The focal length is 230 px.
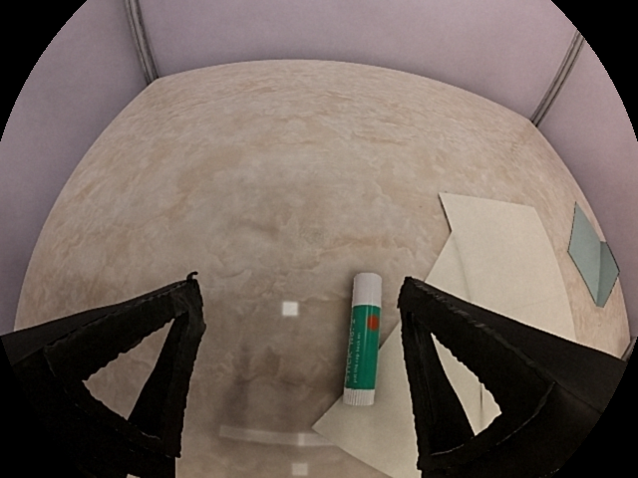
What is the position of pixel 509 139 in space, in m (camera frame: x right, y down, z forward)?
(0.388, -0.202, 0.322)

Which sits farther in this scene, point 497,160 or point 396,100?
point 396,100

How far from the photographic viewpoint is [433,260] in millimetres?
178

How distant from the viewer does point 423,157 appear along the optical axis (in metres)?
0.245

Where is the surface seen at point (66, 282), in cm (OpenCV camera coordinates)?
(-27.3, 4.7, 13.5)

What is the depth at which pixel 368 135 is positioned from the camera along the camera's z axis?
256 mm

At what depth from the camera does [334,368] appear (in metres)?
0.134

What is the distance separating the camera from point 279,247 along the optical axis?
175mm

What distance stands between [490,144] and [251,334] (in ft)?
1.426

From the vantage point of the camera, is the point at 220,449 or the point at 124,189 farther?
the point at 124,189

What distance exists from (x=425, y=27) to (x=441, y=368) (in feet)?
2.124

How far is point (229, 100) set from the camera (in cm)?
29.3

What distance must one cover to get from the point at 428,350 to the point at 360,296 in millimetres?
81

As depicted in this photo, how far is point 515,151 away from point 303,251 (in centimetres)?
44.3

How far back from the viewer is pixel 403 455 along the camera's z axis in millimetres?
99

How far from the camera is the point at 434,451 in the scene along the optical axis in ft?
0.129

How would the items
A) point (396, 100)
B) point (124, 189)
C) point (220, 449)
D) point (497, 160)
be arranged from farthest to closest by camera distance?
point (396, 100), point (497, 160), point (124, 189), point (220, 449)
